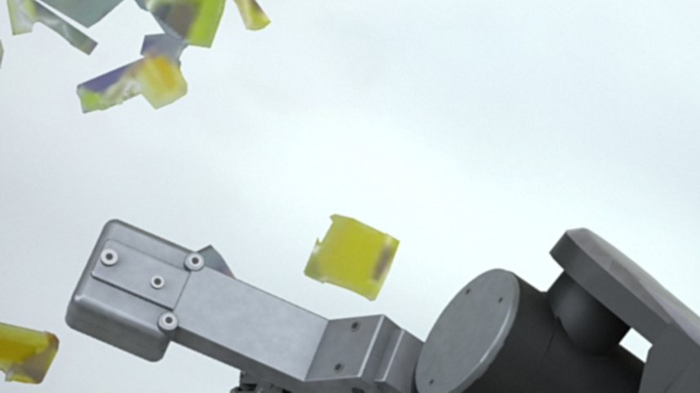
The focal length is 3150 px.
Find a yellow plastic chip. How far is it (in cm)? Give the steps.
Location: (362, 255)
Endpoints: (315, 241), (389, 271)
Size in the image = √((389 − 315)² + (271 − 241)²) = 80 px
Real size ≈ 3.9 cm
Distance = focal length × real size ÷ size in the image = 3150 × 3.9 ÷ 80 = 153.6 cm
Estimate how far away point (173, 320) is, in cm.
124.7
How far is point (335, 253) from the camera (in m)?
1.510
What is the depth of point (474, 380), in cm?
118.5
